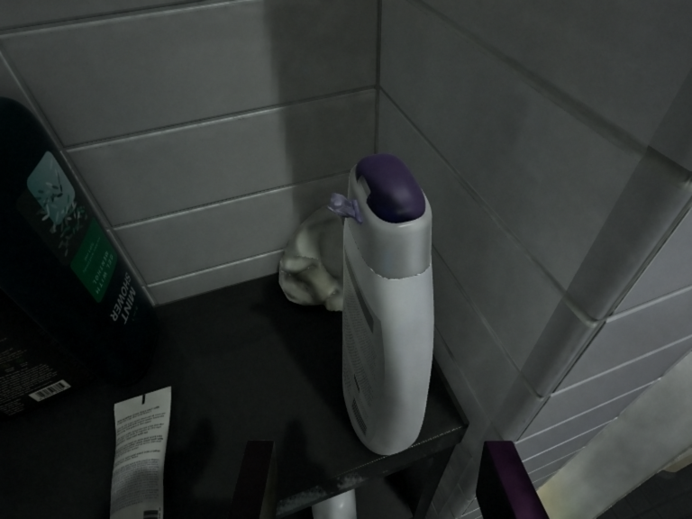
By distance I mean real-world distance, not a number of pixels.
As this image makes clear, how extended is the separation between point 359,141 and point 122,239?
0.709 ft

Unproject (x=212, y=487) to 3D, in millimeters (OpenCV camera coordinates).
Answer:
(-97, 165, 309)

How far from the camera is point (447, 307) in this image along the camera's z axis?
12.60 inches

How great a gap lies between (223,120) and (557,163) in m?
0.23

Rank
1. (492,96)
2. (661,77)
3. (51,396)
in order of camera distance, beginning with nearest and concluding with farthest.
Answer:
(661,77) → (492,96) → (51,396)

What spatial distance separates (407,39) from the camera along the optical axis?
267mm

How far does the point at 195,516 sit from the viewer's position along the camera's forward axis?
0.30 meters

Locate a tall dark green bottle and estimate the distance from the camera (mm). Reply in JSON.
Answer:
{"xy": [113, 341], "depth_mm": 318}

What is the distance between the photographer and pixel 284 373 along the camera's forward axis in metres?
0.37

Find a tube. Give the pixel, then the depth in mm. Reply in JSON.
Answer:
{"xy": [147, 456], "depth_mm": 303}

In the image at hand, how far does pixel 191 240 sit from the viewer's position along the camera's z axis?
1.245 ft

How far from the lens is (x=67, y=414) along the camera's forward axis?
349mm

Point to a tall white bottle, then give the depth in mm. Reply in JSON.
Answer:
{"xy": [390, 259], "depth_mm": 177}

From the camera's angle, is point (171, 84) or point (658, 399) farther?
point (658, 399)

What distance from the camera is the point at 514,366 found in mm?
250

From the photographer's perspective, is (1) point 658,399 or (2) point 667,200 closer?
(2) point 667,200

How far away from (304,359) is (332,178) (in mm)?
163

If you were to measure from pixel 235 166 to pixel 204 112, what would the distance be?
0.05 meters

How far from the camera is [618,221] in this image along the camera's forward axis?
15.2 centimetres

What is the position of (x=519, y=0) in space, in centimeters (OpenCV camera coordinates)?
(6.9, -10.3, 16.9)
